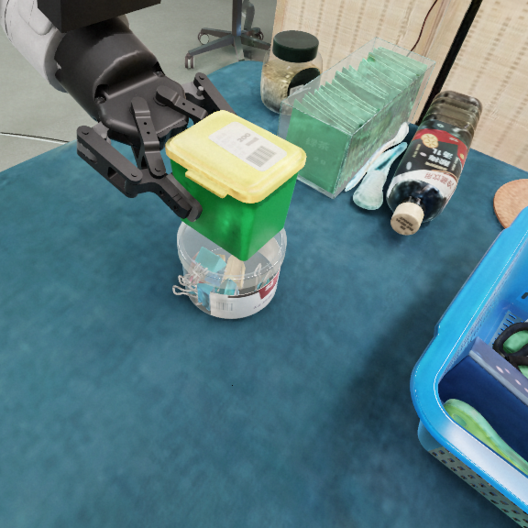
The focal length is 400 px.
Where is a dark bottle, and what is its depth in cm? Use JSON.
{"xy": [431, 185], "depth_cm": 43.5}
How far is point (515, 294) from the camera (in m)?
0.403
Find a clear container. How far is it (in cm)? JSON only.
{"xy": [247, 297], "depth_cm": 36.0}
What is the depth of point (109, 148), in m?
0.298
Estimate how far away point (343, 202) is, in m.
0.505
